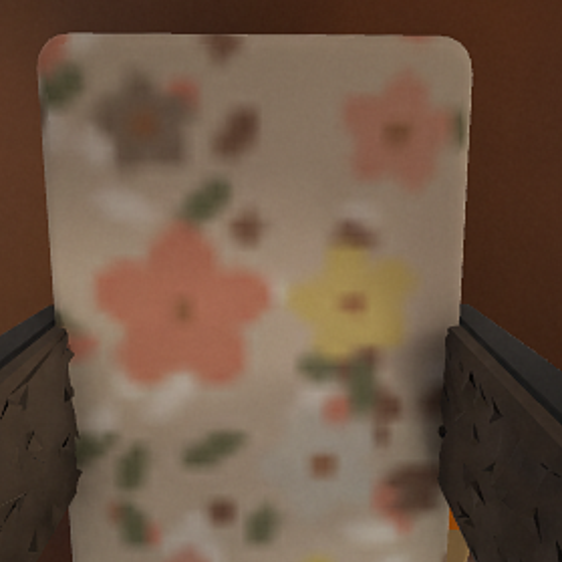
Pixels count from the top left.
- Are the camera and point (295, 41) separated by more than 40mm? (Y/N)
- Y.
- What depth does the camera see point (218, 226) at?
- About 72mm from the camera.
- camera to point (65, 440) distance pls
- 70mm, roughly.
